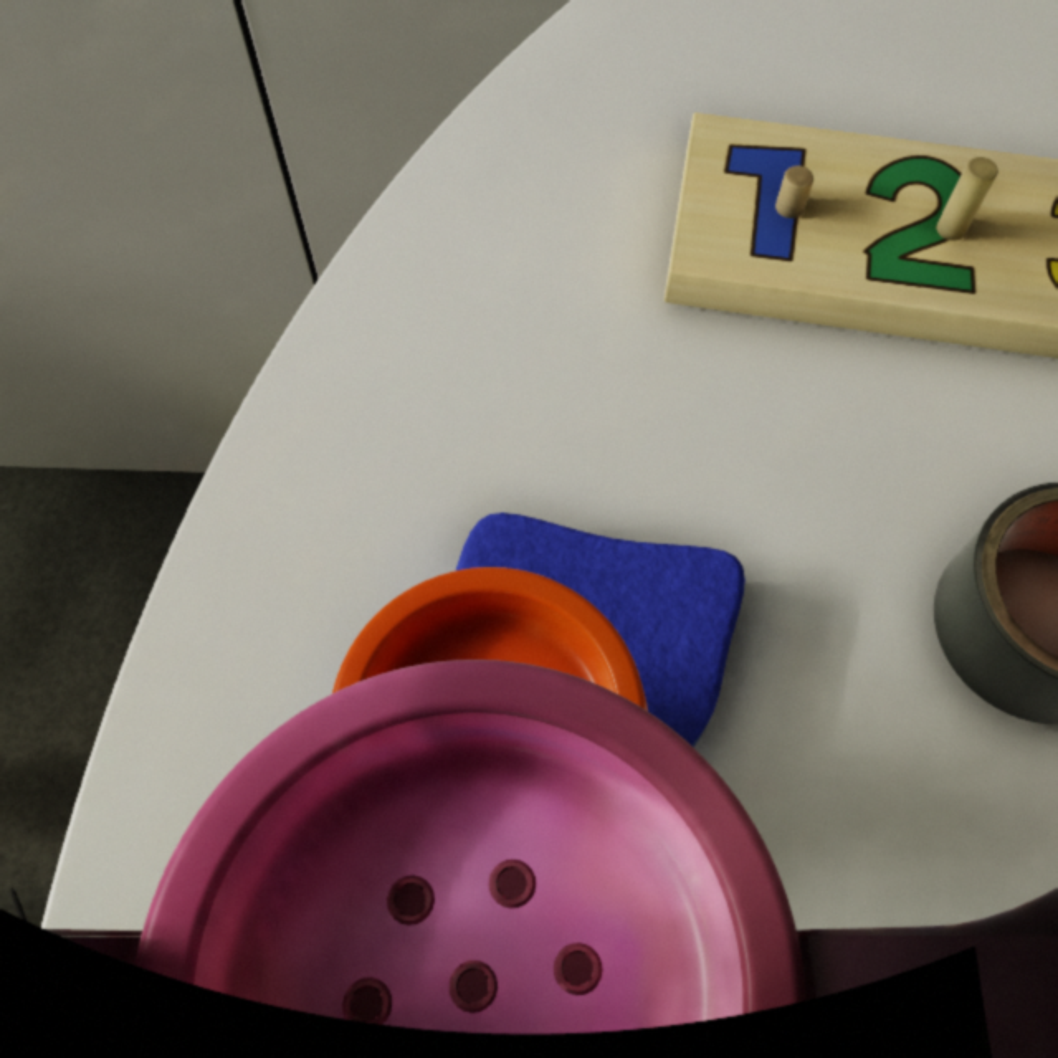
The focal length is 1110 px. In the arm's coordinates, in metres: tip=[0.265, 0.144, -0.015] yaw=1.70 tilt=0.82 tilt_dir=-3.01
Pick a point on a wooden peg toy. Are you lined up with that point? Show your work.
Wooden peg toy: at (784, 250)
Going straight down, the gripper lands at: (480, 979)
Error right in the image: about 0.070 m
Error up in the image: about 0.173 m
Image right, in the arm's axes = (cos(yaw), sin(yaw)) = (cos(1.70), sin(1.70)) = (-0.129, 0.992)
Image up, in the arm's axes = (-sin(yaw), cos(yaw)) = (-0.992, -0.129)
Move = error right * image right + error up * image up = 0.070 * (-0.129, 0.992) + 0.173 * (-0.992, -0.129) = (-0.181, 0.047) m
Goal = tip + move = (0.265, 0.144) + (-0.181, 0.047) = (0.084, 0.191) m
Distance to move = sqrt((-0.181)^2 + 0.047^2) = 0.187 m
Lined up (within 0.02 m)? 0.187 >= 0.02, so no
